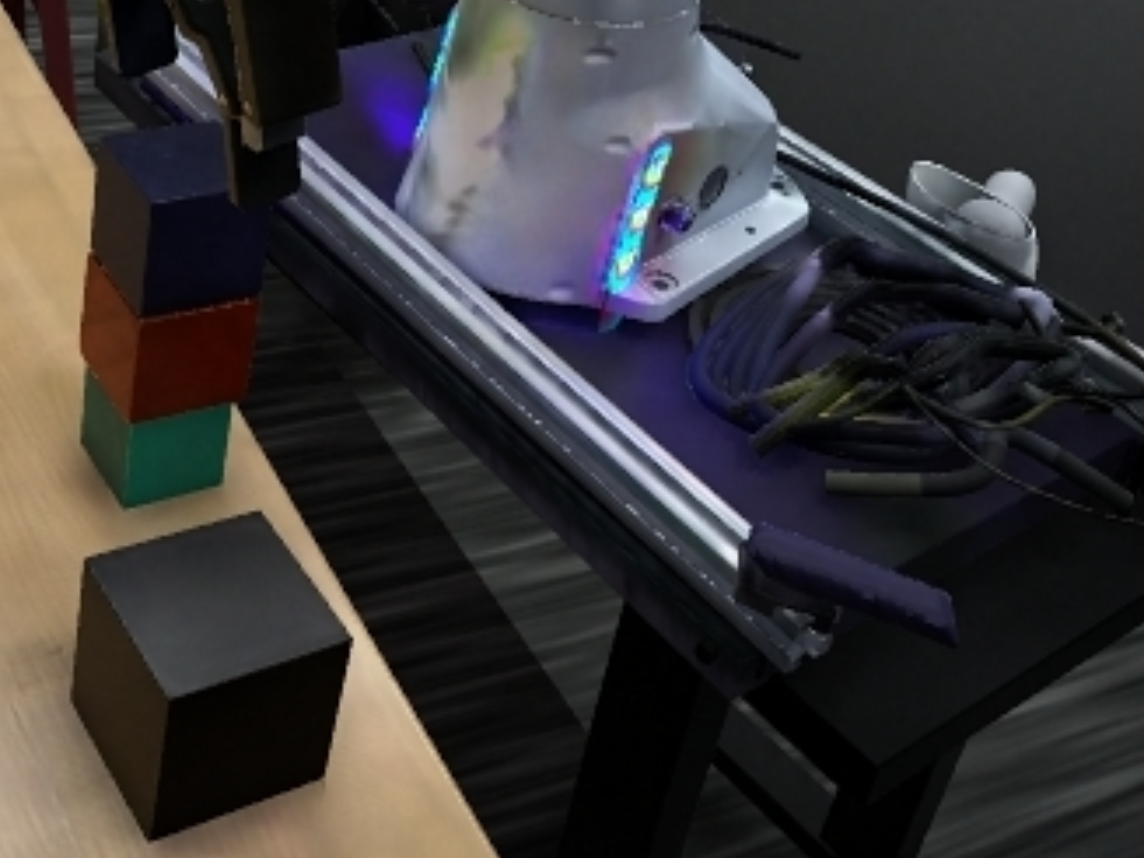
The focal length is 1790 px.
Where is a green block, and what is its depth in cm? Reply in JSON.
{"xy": [159, 460], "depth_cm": 70.2}
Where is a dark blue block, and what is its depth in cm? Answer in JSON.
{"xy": [194, 229], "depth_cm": 64.5}
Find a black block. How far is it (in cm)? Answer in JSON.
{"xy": [260, 681], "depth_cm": 56.1}
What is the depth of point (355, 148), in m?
0.974
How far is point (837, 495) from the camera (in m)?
0.771
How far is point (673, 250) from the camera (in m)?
0.884
